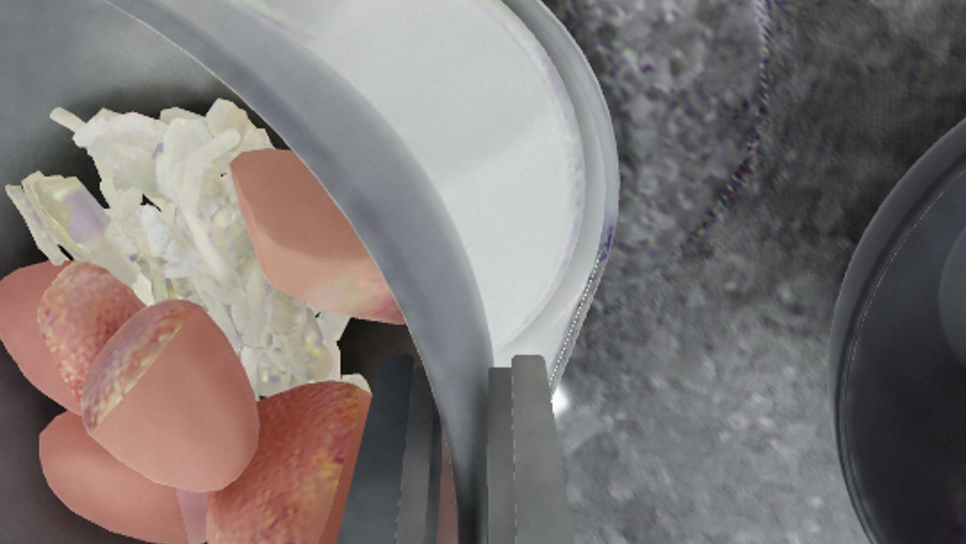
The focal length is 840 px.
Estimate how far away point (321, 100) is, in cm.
10.0
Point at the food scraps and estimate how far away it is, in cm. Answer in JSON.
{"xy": [294, 329], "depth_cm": 16.7}
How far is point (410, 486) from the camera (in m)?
0.092
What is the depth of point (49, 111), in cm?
17.1
